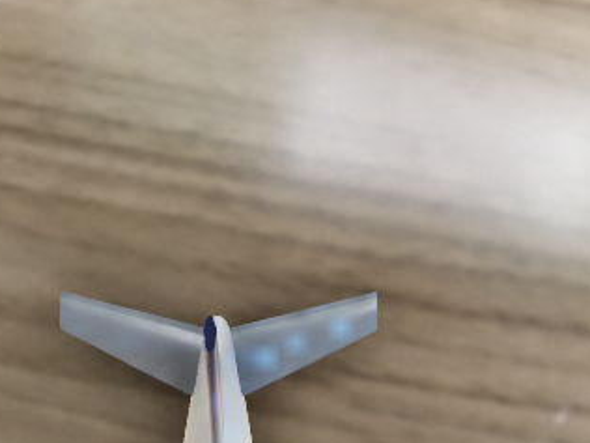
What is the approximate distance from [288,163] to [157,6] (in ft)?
0.12

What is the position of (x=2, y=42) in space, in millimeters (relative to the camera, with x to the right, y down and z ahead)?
(-54, -33, 178)

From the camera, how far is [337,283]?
17.8cm

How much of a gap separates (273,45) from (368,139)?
0.95 inches

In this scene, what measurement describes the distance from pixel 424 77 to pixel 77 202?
0.218ft

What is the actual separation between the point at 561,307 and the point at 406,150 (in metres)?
0.04

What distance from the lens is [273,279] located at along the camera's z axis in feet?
0.58

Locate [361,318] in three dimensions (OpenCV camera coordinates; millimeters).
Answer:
(10, 15, 156)

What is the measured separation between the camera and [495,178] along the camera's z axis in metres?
0.18

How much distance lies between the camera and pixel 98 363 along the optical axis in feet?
0.58

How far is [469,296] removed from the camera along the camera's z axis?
0.18m

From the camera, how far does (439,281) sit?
0.18m

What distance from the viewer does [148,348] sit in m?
0.15

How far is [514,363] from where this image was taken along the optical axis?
178 millimetres

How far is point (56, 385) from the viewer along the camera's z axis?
0.574 feet

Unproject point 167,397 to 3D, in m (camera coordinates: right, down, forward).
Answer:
(-0.023, 0.031, 0.176)
